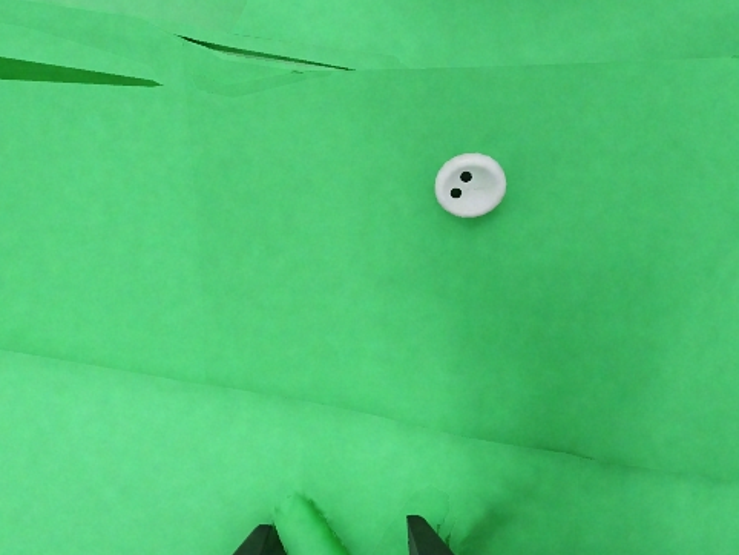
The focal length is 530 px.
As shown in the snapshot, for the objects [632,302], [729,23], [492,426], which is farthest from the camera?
[492,426]

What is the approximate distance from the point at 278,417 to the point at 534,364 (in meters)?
0.05

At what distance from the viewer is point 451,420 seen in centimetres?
10.9

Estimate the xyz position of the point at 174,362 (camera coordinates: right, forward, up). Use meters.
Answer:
(-0.042, 0.112, -0.019)

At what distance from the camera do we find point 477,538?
0.11 metres

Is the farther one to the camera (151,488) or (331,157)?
(151,488)

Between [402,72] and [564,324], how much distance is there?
0.170 feet

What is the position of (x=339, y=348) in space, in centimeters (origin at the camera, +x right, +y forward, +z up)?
(-0.6, 10.4, -1.4)

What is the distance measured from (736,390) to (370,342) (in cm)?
6.6

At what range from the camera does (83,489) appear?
0.367ft

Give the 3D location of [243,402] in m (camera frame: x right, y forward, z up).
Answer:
(-0.028, 0.113, -0.027)

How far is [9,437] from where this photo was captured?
0.11m

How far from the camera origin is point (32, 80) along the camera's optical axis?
7.5cm

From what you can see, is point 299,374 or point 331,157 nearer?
point 331,157

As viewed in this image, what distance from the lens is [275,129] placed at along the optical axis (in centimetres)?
7.7

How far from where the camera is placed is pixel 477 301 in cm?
9.4

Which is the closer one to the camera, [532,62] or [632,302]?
[532,62]

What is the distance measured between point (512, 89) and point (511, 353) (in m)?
0.05

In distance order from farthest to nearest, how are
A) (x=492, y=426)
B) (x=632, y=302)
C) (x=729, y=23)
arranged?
1. (x=492, y=426)
2. (x=632, y=302)
3. (x=729, y=23)

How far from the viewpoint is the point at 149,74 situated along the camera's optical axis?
0.07m

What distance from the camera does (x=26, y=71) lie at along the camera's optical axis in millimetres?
74

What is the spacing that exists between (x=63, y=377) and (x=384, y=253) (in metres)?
0.08
